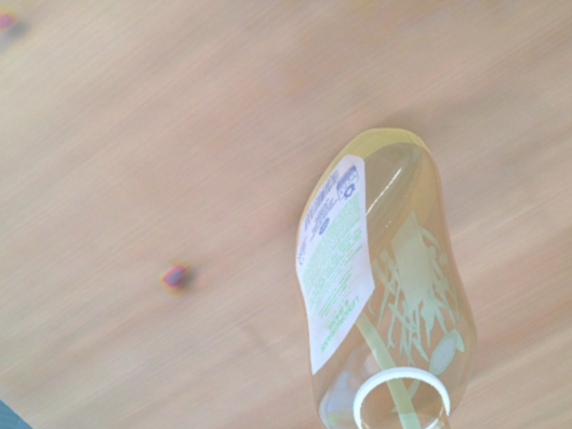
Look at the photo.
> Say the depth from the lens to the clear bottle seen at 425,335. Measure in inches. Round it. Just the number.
8
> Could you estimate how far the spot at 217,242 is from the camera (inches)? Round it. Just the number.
13
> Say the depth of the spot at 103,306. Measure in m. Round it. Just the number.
0.34
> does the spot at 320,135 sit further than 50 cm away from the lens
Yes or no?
no
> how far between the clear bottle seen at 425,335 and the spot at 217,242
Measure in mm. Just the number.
144
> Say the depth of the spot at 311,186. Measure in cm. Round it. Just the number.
32
